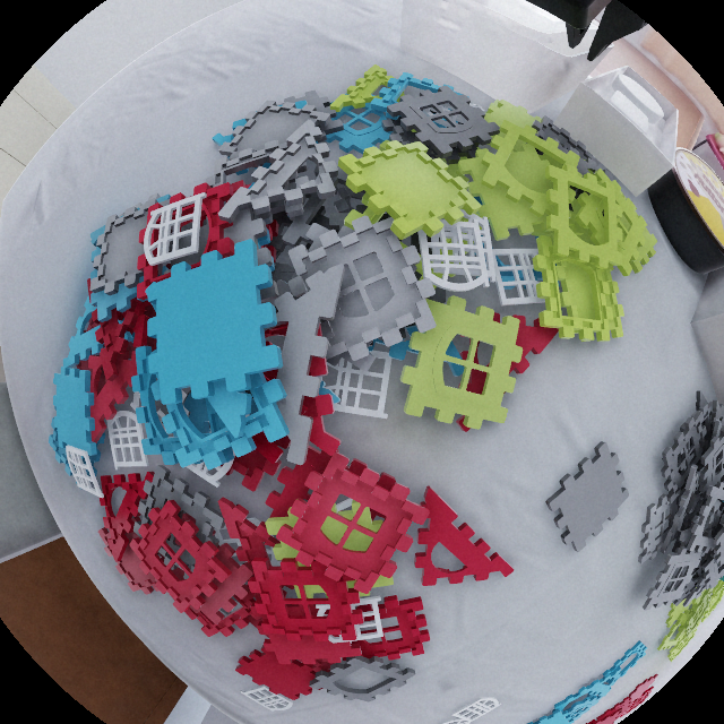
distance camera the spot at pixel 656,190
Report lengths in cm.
Its depth is about 13.3 centimetres.
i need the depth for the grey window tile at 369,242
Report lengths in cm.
11.8 centimetres.
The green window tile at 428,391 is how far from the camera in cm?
Depth: 12.4 centimetres.
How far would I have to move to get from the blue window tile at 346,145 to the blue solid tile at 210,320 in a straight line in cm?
12.7 centimetres
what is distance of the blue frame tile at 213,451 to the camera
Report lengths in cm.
10.0 centimetres from the camera.
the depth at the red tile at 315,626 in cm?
It's about 11.2 centimetres away.
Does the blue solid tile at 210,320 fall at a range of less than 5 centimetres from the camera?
No.
